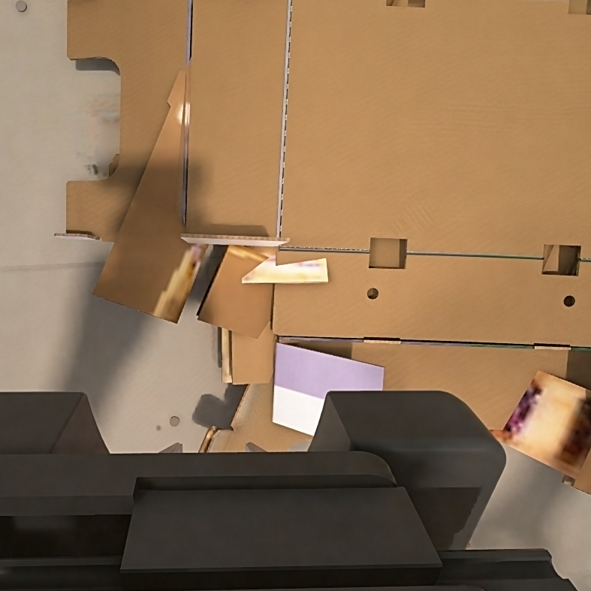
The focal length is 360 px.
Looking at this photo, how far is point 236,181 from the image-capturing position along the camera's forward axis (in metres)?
0.344

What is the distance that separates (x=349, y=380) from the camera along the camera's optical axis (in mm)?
346

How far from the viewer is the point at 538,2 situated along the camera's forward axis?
1.264 ft

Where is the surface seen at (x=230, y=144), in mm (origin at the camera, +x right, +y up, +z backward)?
(-69, 146, -339)

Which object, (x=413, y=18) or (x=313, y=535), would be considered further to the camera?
(x=413, y=18)

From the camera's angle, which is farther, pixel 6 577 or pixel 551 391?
pixel 551 391

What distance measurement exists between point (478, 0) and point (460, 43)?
0.042 metres

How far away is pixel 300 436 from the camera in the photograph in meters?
0.394

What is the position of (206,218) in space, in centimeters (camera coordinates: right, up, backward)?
(-9.4, 7.6, -34.1)

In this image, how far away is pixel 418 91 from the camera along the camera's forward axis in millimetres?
372

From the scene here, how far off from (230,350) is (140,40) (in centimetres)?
32.4

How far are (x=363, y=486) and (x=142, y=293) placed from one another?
309mm

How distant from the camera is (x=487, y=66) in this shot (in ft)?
1.257

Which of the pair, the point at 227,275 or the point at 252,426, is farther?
the point at 252,426

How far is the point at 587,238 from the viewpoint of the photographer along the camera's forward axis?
425mm

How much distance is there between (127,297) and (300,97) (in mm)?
251

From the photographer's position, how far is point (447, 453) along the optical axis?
5.0 centimetres
